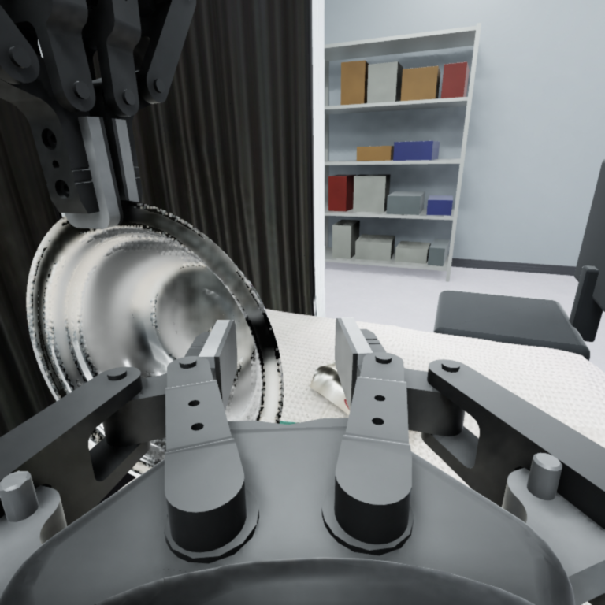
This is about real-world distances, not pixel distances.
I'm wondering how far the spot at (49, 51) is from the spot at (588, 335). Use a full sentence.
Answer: The estimated distance from the spot at (49, 51) to the spot at (588, 335) is 59.4 in.
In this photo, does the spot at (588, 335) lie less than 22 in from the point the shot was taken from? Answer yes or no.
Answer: No
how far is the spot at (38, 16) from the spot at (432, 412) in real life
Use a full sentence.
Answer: The actual distance between the spot at (432, 412) and the spot at (38, 16) is close to 6.3 in.
